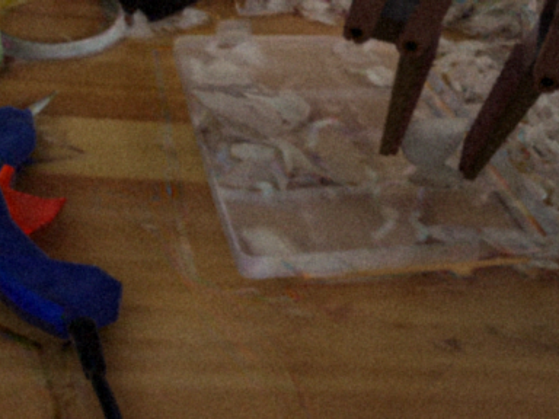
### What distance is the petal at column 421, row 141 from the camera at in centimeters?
25.6

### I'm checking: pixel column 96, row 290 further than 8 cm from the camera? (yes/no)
Yes.

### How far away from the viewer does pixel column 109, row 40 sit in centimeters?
35.9

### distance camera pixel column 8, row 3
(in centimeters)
37.6

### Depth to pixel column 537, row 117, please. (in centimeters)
35.3

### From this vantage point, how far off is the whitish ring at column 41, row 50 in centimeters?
33.7

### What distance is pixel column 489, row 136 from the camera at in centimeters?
23.1

